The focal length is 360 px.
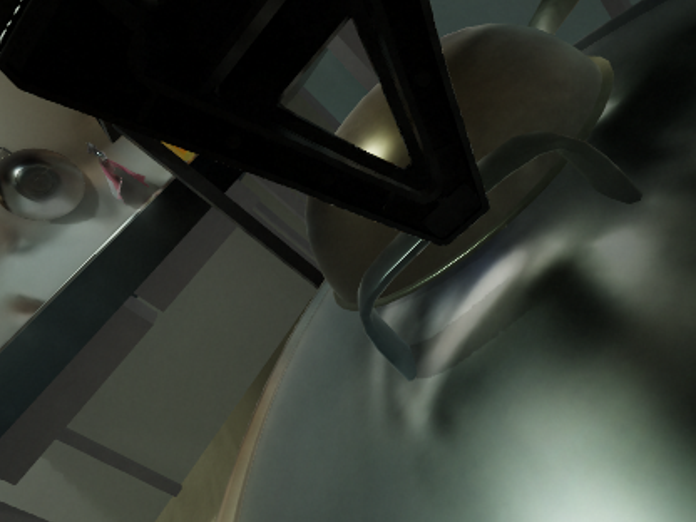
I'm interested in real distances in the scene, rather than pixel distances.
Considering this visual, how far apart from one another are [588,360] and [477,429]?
0.033m

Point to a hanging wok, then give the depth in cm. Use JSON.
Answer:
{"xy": [30, 193], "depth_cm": 136.2}

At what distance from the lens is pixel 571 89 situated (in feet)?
0.475

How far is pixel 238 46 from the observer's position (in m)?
0.064

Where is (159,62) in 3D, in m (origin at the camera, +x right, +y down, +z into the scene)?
(-0.031, -0.033, 0.059)

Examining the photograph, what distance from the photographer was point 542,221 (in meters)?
0.129

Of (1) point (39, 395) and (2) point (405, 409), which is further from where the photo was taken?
(1) point (39, 395)

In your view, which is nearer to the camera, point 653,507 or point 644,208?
point 653,507

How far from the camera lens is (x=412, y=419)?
0.393 ft

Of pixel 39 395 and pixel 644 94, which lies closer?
pixel 644 94

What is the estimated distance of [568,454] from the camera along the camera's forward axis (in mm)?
79

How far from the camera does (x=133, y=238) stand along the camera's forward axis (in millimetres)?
1053

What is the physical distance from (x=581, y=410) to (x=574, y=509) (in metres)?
0.019

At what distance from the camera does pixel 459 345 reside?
123 mm

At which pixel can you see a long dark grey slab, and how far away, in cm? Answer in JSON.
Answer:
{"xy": [25, 373], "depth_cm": 94.5}

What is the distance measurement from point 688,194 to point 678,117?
0.038 metres

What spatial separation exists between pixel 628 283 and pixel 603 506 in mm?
51

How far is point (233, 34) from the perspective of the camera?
62 mm

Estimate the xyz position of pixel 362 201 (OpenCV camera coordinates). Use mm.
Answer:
(3, -13, 78)
